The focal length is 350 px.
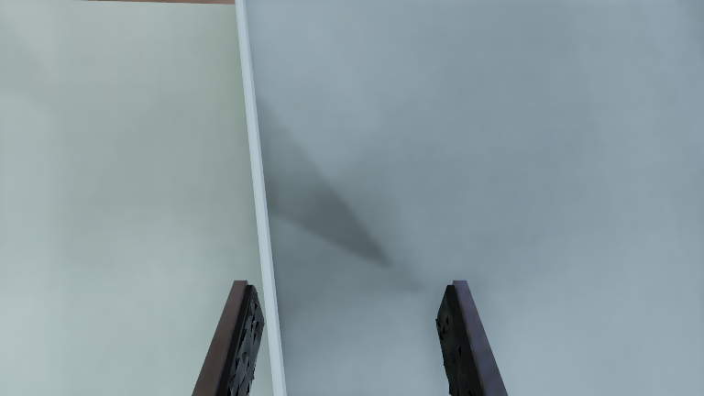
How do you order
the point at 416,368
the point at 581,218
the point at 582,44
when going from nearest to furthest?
the point at 416,368 → the point at 581,218 → the point at 582,44

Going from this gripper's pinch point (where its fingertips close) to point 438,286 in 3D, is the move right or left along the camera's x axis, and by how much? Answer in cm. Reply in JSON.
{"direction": "right", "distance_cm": 3.4}

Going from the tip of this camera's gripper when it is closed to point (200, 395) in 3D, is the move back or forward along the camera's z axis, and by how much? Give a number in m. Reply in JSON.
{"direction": "back", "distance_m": 0.032}

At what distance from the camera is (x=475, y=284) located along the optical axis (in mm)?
136

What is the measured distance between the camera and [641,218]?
0.155m

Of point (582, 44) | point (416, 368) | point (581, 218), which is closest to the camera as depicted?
point (416, 368)

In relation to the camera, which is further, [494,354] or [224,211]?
[224,211]

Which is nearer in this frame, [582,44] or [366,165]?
[366,165]

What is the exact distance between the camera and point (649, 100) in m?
0.171

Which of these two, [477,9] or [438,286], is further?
[477,9]

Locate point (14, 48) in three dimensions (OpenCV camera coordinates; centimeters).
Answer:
(-15.8, -7.0, 16.3)

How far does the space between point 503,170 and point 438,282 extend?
0.057 metres

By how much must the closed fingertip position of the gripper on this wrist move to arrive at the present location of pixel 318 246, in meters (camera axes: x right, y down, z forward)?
(-0.012, -0.017, 0.014)

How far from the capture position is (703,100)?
17.6cm

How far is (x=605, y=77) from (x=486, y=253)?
110 millimetres

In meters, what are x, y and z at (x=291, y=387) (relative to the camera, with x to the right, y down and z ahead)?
(-0.020, 0.064, 0.118)

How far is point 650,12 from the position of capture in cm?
18.4

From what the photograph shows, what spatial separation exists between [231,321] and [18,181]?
130 mm

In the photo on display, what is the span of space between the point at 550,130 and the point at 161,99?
7.19 inches

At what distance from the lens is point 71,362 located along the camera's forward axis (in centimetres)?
14.0

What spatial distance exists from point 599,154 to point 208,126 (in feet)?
0.600

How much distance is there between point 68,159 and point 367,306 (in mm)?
147

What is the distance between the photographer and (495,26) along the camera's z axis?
0.165m

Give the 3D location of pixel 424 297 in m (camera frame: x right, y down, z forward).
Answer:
(0.028, 0.038, 0.132)

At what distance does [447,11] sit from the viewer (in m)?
0.163

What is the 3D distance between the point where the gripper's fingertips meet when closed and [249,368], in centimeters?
3.6

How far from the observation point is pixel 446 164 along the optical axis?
0.146m
